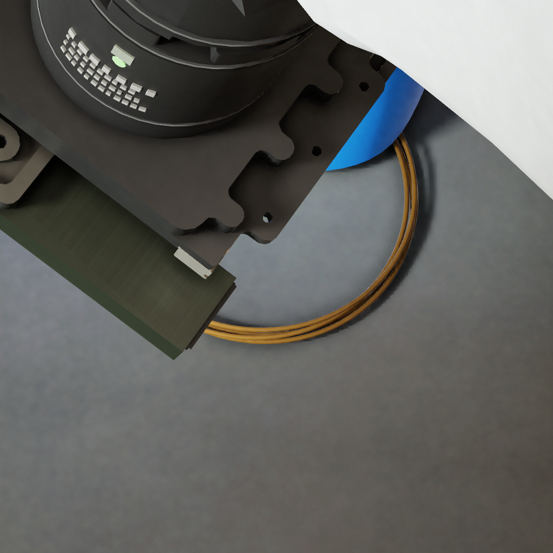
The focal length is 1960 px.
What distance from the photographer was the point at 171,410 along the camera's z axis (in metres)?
0.719

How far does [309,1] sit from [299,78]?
18.3 cm

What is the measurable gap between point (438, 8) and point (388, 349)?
0.509 meters

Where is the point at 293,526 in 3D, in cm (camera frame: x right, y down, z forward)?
(0.6, 9.0, 70.6)

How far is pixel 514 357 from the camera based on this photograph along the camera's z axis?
73.3cm

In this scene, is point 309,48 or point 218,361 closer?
point 309,48

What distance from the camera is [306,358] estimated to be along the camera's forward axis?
72.9cm

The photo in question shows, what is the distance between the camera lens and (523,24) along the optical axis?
20.9 cm

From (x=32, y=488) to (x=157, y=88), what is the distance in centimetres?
33.5

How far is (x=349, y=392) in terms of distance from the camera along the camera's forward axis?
725 millimetres

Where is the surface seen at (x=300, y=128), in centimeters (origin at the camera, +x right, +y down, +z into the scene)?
(0.5, -3.3, 44.1)

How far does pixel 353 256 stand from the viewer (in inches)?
29.39

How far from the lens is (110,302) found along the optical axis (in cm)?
44.0

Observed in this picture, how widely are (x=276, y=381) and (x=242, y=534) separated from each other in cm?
5.9

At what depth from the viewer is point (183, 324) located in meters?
0.441

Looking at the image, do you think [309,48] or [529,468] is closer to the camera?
[309,48]

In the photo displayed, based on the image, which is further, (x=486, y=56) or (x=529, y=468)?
(x=529, y=468)

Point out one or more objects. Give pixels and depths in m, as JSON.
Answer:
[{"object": "coiled strands", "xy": [356, 306], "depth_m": 0.735}]
